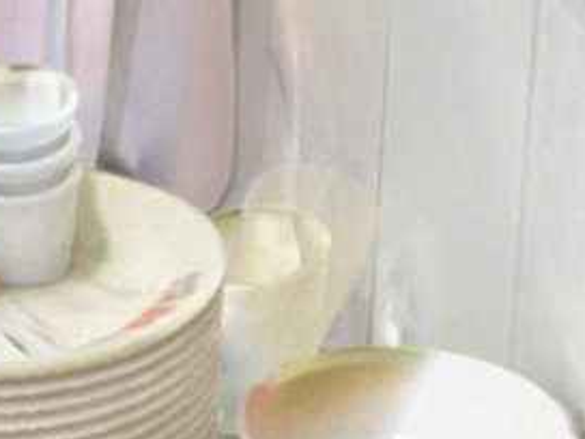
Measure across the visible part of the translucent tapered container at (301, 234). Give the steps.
Actual size ≈ 8.3 cm
Opposite edges: (249, 326), (338, 172)
Size in pixels = √((338 − 249)² + (326 − 172)²) = 178 px
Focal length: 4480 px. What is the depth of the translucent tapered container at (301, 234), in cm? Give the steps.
Depth = focal length × actual size / size in pixels = 4480 × 8.3 / 178 = 208.9 cm
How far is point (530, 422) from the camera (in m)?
1.837
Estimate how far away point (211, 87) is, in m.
2.261
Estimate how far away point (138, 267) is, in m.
1.834
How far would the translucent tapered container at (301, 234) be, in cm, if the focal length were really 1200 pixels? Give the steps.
Depth = focal length × actual size / size in pixels = 1200 × 8.3 / 178 = 56.0 cm
